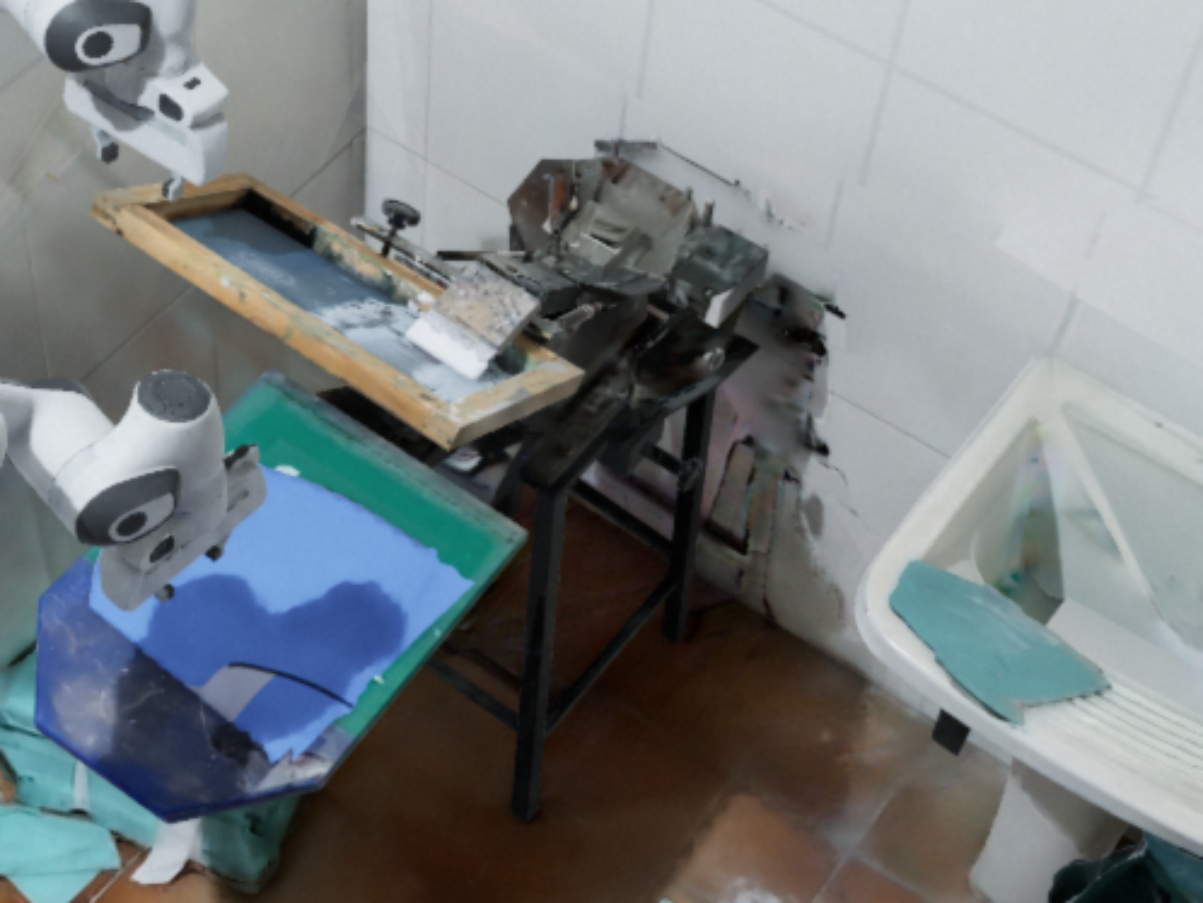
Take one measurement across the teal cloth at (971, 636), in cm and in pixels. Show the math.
Real span ≈ 22.4 cm
Edge pixels: (898, 581), (1060, 702)
Span in pixels = sqrt((1060 - 898)^2 + (702 - 581)^2) = 202 px
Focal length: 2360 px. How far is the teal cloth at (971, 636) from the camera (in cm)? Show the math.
Distance = focal length * real span / span in pixels = 2360 * 22.4 / 202 = 261.7 cm
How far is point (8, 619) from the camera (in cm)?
339.0
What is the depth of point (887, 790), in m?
3.512
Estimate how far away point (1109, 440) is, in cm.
286.9
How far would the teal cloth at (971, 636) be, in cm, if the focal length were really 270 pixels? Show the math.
Distance = focal length * real span / span in pixels = 270 * 22.4 / 202 = 29.9 cm
